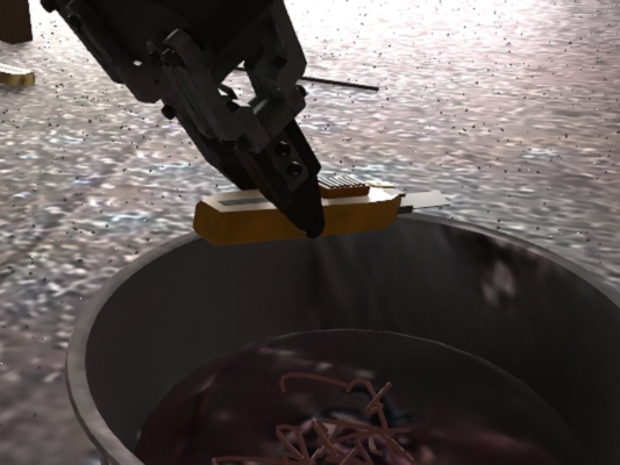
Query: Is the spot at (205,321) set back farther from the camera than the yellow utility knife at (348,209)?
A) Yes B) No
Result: A) Yes
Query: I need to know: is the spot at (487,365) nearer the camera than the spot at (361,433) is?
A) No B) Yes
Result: A) No
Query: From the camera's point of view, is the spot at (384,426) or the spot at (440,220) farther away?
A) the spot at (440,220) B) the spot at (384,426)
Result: A) the spot at (440,220)
